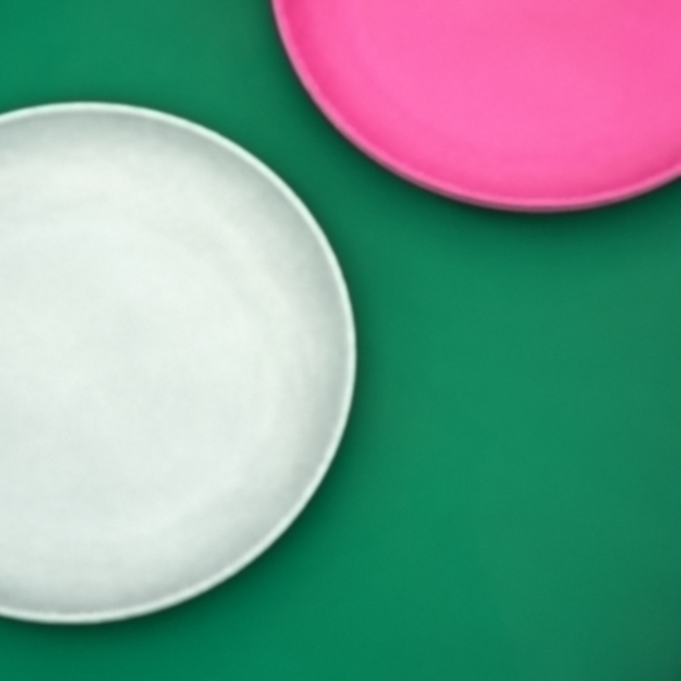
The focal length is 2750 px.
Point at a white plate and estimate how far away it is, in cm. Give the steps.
Position in the image: (97, 268)
Edge pixels: (76, 102), (76, 623)
Size in the image = 623 - 102 = 521 px
Actual size ≈ 19.5 cm
Distance = focal length · actual size / size in the image = 2750 · 19.5 / 521 = 102.9 cm
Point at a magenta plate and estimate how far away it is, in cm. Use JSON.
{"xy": [551, 11], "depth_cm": 105.5}
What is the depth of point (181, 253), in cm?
101.7
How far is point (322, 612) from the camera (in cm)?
96.6
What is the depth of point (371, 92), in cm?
104.0
